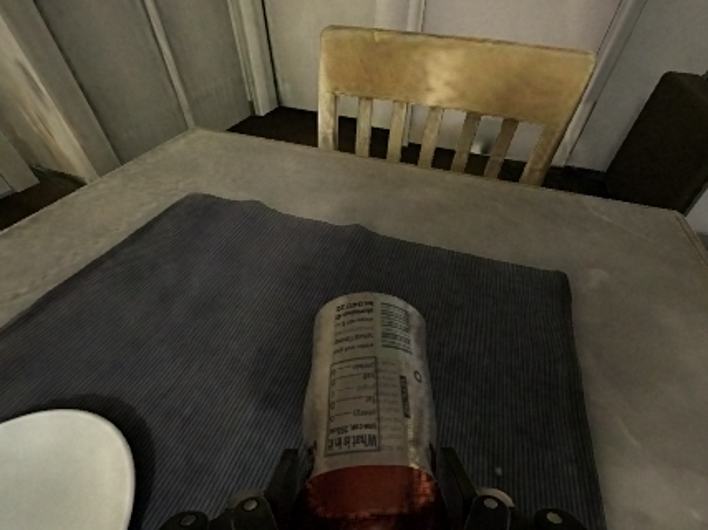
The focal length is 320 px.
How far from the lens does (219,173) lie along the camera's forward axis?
1.508ft

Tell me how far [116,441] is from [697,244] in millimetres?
571

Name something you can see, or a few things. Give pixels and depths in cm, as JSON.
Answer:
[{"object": "chair", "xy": [421, 58], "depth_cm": 51.0}]

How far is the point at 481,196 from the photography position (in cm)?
42.3

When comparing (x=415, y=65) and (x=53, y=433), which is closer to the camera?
(x=53, y=433)

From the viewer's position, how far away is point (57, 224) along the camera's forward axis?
1.229 ft

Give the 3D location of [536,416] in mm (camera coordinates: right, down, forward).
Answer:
(127, 104, 219)

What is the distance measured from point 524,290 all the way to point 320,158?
34.3 cm

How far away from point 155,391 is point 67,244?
22.6 centimetres

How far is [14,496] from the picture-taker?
0.188 meters

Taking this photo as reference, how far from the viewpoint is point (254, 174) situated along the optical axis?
0.457 m

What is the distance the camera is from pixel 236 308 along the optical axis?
0.286 m

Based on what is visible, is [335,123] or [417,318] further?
[335,123]

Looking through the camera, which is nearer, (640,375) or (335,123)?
(640,375)

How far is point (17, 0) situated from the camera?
123.1 cm

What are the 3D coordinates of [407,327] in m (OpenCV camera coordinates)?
(0.029, 0.033, 0.170)

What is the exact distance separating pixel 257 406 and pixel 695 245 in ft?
1.600

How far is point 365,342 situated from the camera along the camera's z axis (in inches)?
6.16
